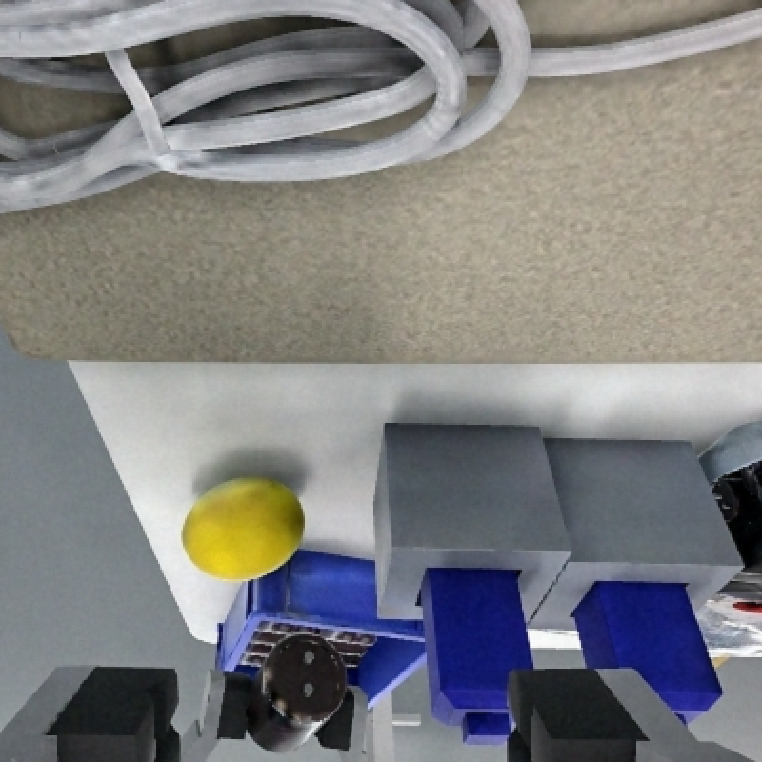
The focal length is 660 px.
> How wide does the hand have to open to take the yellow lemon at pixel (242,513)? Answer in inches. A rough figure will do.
3 inches.
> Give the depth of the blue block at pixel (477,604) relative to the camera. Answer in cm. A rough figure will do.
33 centimeters.
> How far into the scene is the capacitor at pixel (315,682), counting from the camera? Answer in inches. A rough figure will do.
8 inches.
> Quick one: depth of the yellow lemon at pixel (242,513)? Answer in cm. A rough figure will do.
39 centimeters.
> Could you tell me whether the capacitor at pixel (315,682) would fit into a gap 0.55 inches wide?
No.
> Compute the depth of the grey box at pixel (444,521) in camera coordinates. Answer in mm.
341 millimeters.
